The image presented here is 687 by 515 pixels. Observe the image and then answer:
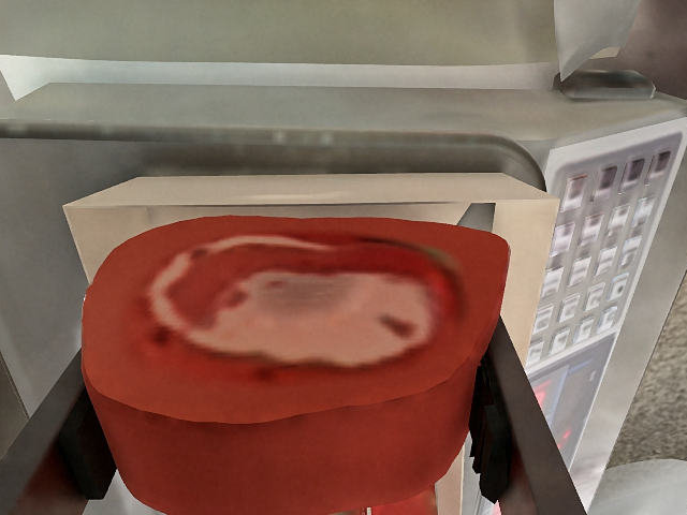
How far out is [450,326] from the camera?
0.346 ft

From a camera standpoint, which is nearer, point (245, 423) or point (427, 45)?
point (245, 423)

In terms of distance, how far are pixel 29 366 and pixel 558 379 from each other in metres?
0.27

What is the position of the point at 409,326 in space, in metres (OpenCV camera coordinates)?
(0.013, 0.014, 0.106)

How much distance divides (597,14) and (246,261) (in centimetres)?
20.4

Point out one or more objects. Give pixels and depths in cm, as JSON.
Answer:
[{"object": "red food slice", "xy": [214, 397], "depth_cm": 9.1}]

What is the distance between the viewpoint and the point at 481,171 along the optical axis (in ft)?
0.62

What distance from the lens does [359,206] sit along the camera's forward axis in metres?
0.20

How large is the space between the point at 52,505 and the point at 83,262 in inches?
3.65

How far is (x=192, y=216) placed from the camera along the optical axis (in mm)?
200

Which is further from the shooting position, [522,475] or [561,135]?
[561,135]

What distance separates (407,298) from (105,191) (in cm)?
11.2

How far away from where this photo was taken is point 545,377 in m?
0.30

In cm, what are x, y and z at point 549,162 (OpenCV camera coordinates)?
(8.1, -3.8, 21.1)

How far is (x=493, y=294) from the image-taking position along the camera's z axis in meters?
0.11

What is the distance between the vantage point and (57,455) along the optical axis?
0.308 feet

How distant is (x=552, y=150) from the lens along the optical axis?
0.21m

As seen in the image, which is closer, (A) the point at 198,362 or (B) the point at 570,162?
(A) the point at 198,362
